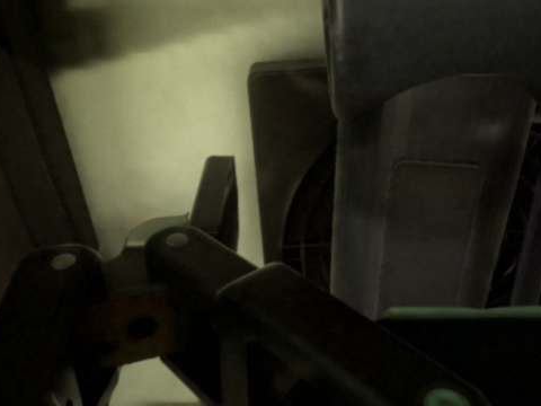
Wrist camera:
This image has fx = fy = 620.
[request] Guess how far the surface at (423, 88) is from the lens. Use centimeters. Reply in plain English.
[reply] The surface at (423, 88) is at a depth of 13.2 cm.
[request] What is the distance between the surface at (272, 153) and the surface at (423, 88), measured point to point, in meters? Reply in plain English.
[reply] The distance of the surface at (272, 153) from the surface at (423, 88) is about 0.066 m.
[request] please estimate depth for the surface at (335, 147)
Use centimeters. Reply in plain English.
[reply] The z-distance from the camera to the surface at (335, 147) is 19.7 cm.
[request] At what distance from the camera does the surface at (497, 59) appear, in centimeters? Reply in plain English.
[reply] The estimated depth of the surface at (497, 59) from the camera is 12.5 cm.
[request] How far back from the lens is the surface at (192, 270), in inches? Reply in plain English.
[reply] The surface at (192, 270) is at a depth of 4.0 in.
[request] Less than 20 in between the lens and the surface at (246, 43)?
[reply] Yes
